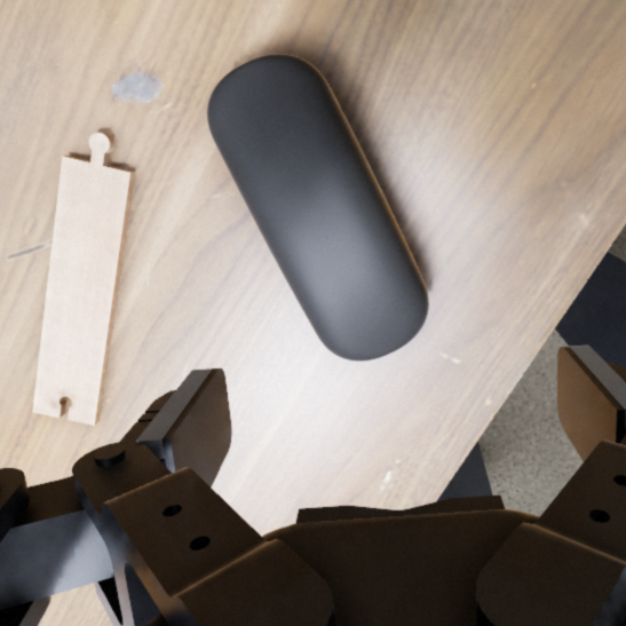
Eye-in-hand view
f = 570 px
depth at the glasses case at (291, 167) (mm): 267
which nearer point (287, 468) or point (358, 288): point (358, 288)
distance from camera to point (529, 489) (mm): 1314
